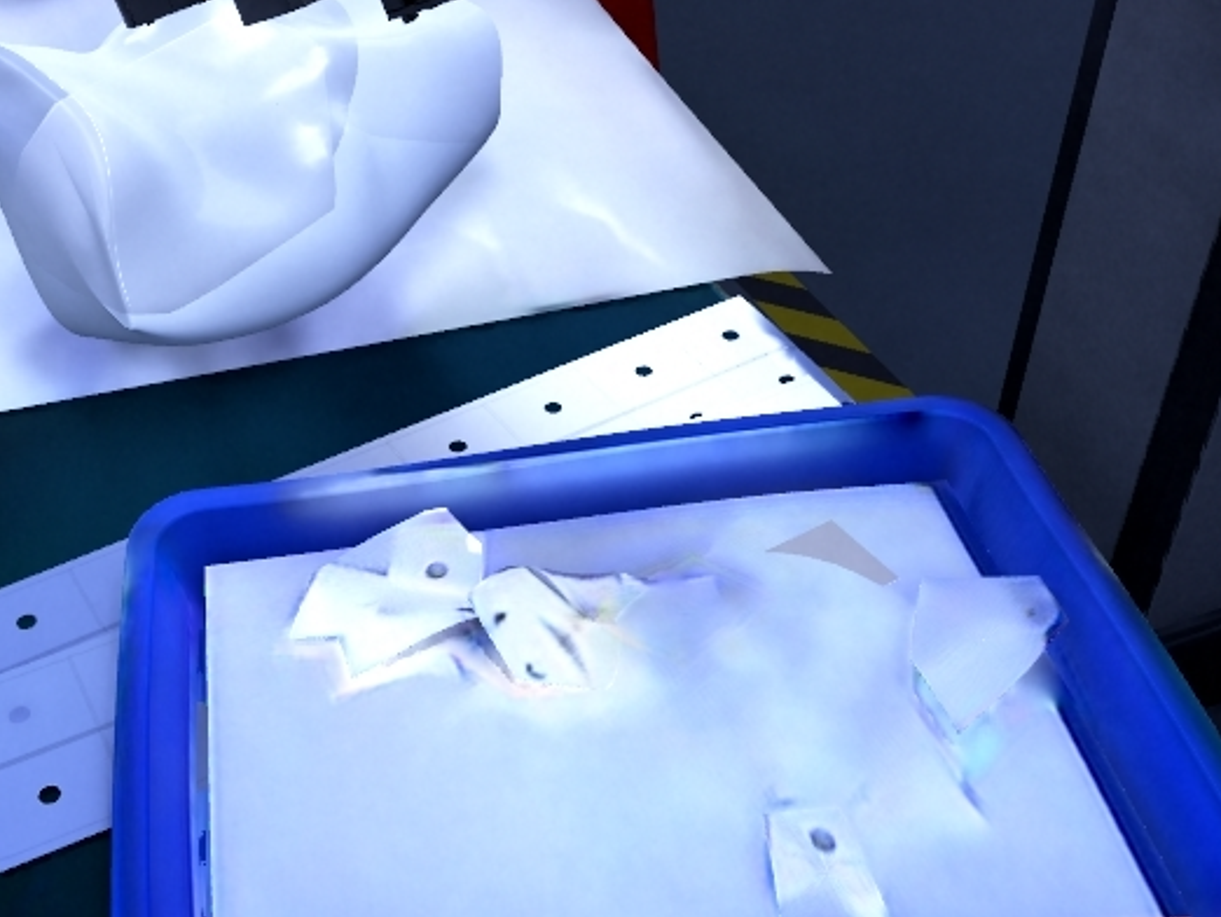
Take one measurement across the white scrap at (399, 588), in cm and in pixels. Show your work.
Physical size ≈ 8.0 cm
Edge pixels: (300, 638), (481, 547)
Size in the image = sqrt((481 - 300)^2 + (638 - 547)^2) = 203 px
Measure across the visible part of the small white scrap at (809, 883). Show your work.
Physical size ≈ 2.9 cm
Edge pixels: (776, 889), (869, 874)
Size in the image = sqrt((869 - 776)^2 + (889 - 874)^2) = 94 px
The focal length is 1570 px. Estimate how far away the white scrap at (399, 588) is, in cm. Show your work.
Distance = focal length * physical size / size in the image = 1570 * 8.0 / 203 = 61.9 cm
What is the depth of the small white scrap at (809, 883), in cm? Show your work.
Distance = focal length * physical size / size in the image = 1570 * 2.9 / 94 = 48.4 cm
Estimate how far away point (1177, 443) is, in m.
0.862
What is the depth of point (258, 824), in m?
0.515
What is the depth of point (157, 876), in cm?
48.6
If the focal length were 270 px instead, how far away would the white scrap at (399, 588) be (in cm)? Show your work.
Distance = focal length * physical size / size in the image = 270 * 8.0 / 203 = 10.6 cm
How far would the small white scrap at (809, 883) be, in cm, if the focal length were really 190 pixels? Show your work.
Distance = focal length * physical size / size in the image = 190 * 2.9 / 94 = 5.9 cm
